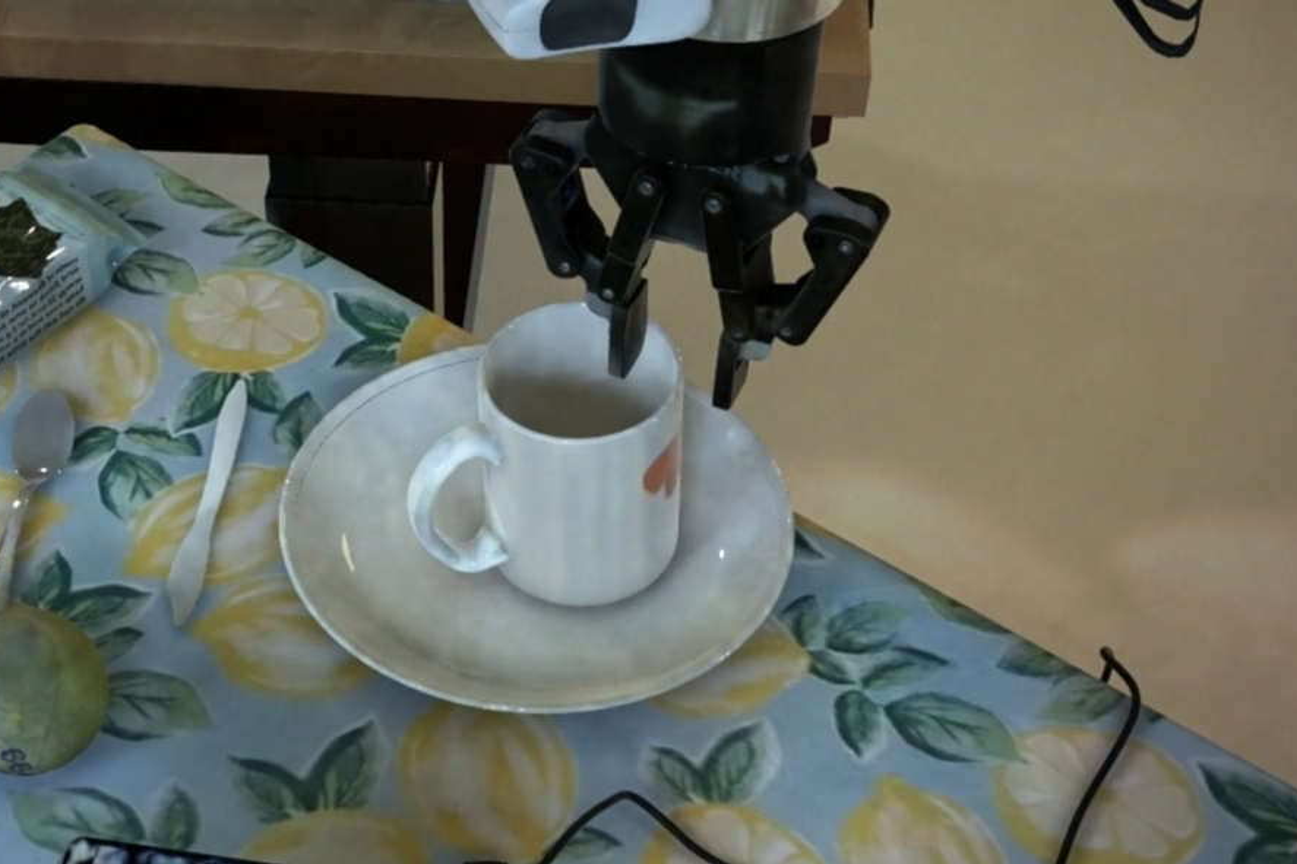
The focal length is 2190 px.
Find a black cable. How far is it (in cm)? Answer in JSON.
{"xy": [1116, 750], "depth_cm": 86.4}
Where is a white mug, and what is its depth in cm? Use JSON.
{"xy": [616, 528], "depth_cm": 88.7}
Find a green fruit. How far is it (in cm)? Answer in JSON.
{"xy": [38, 706], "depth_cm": 83.4}
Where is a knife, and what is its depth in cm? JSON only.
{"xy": [184, 585], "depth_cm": 94.4}
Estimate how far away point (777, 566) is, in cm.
90.8
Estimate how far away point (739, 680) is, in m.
0.90
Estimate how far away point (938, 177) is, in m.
2.35
